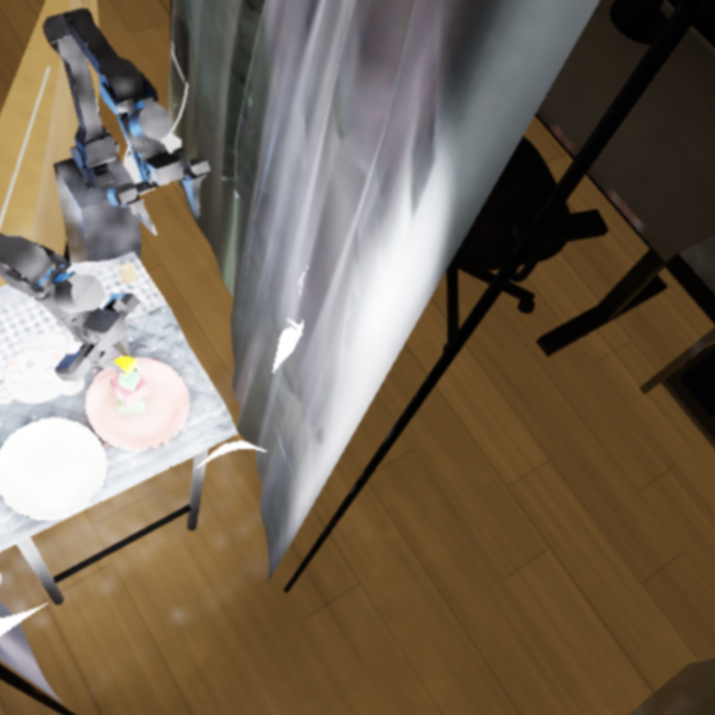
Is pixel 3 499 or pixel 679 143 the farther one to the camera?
pixel 679 143

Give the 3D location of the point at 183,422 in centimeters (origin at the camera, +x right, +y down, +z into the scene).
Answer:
(-34.0, 12.6, 155.4)

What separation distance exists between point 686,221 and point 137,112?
1.503 metres

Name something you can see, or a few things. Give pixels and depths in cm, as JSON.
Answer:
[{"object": "white plate", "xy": [54, 478], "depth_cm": 147.2}]

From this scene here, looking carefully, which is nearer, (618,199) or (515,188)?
(618,199)

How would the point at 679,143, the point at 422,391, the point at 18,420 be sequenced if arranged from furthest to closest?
the point at 679,143, the point at 18,420, the point at 422,391

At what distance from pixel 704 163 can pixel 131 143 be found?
164.4 centimetres

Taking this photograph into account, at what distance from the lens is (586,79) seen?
92.57 inches

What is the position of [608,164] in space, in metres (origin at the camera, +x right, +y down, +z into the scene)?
(0.680, -0.523, 2.208)

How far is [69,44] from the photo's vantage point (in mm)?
1516

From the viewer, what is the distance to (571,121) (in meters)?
2.257

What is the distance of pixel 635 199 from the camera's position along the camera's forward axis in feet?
7.119

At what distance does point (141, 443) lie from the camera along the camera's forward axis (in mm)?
1536

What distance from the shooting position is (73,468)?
148.9 cm

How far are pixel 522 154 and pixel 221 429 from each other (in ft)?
4.732

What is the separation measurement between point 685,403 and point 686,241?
0.742 metres

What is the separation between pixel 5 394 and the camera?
5.023 feet

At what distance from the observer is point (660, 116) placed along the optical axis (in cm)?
234.4
